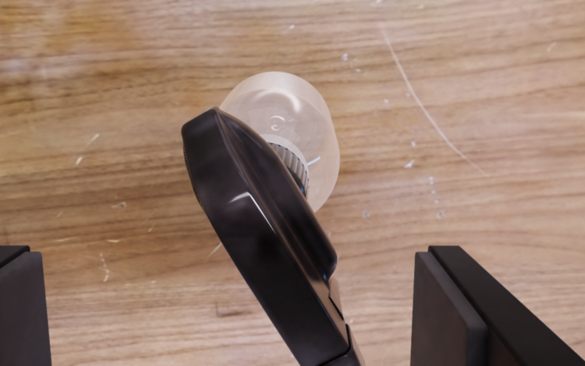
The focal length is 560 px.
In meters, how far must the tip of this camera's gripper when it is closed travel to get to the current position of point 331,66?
0.22

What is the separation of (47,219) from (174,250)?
7.9 centimetres

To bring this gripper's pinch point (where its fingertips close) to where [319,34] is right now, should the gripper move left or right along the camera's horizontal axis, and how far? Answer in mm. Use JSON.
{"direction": "right", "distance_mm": 28}

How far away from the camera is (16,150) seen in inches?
13.08

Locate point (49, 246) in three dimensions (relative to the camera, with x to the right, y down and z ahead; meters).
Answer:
(-0.151, 0.039, 0.350)

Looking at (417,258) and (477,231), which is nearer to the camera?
(417,258)

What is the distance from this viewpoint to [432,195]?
1.111 ft

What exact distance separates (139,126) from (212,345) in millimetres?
150

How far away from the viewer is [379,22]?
310mm

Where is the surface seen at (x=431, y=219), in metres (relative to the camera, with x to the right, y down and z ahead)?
(0.085, 0.022, 0.343)

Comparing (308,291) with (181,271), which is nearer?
(308,291)

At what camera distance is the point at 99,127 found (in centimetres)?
32.8

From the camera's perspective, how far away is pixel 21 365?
108 mm

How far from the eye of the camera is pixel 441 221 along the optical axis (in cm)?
34.3

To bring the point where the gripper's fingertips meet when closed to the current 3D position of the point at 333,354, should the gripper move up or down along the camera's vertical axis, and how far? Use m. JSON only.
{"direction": "down", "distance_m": 0.022}

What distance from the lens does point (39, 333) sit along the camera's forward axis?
0.381 ft

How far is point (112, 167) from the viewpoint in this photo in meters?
0.34

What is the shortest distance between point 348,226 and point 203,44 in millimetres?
137

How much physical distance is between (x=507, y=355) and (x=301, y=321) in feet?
0.29

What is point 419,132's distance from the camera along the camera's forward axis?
328 millimetres

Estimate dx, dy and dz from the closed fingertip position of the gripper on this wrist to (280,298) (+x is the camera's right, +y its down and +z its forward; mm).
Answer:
(10, 5, 36)

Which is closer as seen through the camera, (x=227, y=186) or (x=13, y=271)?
(x=13, y=271)

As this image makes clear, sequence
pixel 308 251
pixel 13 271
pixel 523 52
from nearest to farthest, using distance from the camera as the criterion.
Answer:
1. pixel 13 271
2. pixel 308 251
3. pixel 523 52

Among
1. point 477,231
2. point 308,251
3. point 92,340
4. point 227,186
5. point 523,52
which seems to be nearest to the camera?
point 227,186

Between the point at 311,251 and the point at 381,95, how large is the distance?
17.1cm

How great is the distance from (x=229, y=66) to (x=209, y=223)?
0.10m

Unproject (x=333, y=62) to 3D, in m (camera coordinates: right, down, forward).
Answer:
(0.023, -0.068, 0.317)
